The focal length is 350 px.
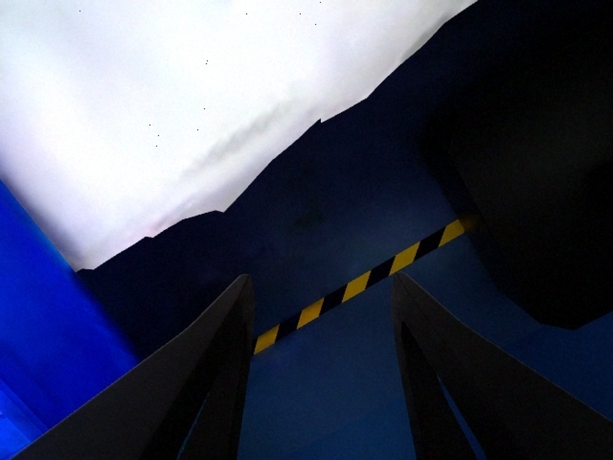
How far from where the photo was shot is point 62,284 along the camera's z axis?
0.733 ft

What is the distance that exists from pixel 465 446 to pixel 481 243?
95.4 cm

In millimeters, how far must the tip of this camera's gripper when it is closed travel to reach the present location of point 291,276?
999

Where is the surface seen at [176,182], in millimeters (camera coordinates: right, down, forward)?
(-84, -31, 229)

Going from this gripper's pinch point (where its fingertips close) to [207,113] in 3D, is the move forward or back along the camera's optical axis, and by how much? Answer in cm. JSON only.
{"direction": "forward", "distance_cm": 10.0}

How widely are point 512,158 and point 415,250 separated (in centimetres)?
39.1

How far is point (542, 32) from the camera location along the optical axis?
0.92m

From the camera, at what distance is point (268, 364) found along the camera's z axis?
1180mm

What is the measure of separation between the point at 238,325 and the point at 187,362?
2.7 centimetres

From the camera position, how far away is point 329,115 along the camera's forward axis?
0.22 metres

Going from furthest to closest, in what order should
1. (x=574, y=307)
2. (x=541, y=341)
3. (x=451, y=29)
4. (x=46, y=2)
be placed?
(x=541, y=341) → (x=451, y=29) → (x=574, y=307) → (x=46, y=2)

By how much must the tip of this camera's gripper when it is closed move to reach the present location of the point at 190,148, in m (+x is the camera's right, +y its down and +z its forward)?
(-0.077, -0.069, 0.105)

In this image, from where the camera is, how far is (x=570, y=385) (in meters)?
1.17

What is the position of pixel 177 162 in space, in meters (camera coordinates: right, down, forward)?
(-0.081, -0.042, 0.221)

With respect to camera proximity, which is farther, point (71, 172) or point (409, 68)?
point (409, 68)

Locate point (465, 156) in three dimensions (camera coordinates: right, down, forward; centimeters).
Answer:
(34.9, -16.0, 77.1)

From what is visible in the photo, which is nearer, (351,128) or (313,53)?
(313,53)

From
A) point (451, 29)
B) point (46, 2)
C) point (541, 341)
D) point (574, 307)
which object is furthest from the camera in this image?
point (541, 341)

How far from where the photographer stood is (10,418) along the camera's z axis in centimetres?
16.3

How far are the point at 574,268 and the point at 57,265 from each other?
990 millimetres

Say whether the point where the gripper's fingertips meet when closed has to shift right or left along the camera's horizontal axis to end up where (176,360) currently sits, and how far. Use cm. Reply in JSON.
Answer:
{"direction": "left", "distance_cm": 2.9}

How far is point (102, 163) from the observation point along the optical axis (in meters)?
0.22

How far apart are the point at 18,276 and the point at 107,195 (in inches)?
2.58

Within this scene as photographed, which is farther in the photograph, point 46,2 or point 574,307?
point 574,307

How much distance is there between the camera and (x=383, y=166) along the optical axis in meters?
1.01

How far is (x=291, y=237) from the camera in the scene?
107.2cm
